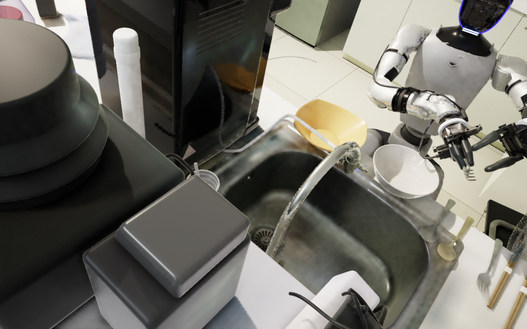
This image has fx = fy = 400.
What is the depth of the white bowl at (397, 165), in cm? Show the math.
Actual span: about 16.4 cm
Opposite edges: (373, 162), (438, 183)
Span in the image = sqrt((438 - 373)^2 + (183 - 162)^2) = 68 px
Distance from the camera = focal length * actual span / span in the image = 400 * 16.4 / 68 = 96.5 cm
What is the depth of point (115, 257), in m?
0.362
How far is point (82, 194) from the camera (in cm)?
42.5
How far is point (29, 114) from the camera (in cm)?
34.4
